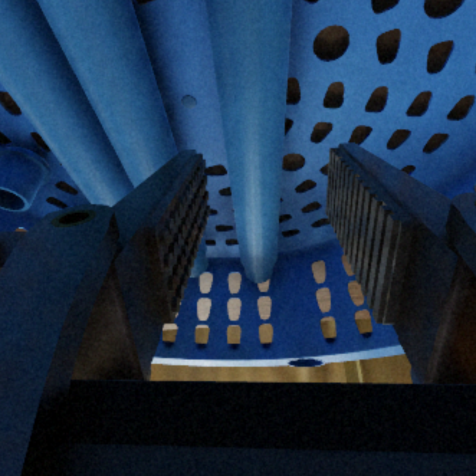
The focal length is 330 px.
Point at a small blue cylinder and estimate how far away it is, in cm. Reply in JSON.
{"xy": [5, 186], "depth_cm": 12.8}
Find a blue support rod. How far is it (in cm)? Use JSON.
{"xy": [252, 79], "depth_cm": 8.9}
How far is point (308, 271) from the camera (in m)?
0.198
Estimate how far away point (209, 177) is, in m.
0.153
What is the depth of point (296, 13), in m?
0.094
